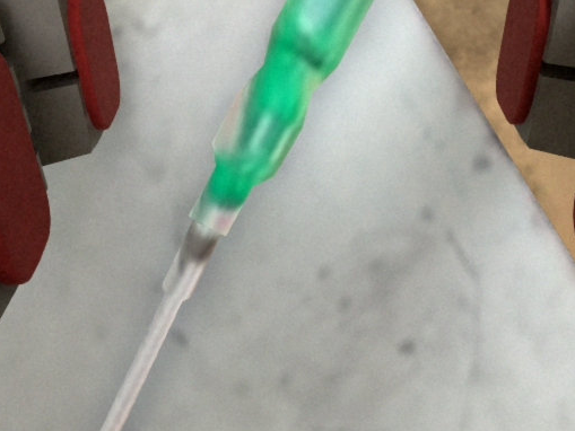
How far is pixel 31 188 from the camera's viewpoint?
0.078m

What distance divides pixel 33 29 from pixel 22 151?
0.125 feet

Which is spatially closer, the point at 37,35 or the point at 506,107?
the point at 37,35

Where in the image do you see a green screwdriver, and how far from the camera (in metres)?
[320,49], 0.142 metres

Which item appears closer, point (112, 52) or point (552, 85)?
point (552, 85)

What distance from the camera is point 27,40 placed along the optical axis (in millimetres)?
101

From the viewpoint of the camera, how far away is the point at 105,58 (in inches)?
5.00

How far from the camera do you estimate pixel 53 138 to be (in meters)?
0.111

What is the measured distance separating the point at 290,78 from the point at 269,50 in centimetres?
1.1

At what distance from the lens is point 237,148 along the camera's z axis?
13.9cm

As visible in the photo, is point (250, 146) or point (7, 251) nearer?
point (7, 251)

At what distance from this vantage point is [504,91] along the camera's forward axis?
0.127 m

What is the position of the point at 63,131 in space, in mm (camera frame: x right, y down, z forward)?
(-48, -18, 112)

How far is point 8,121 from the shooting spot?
0.072m

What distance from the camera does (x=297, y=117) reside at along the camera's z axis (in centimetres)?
14.4

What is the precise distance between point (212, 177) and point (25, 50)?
2.24 inches

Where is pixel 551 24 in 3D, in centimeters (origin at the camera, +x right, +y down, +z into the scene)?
(5.2, -3.7, 10.3)

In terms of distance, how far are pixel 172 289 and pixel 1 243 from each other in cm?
7.9
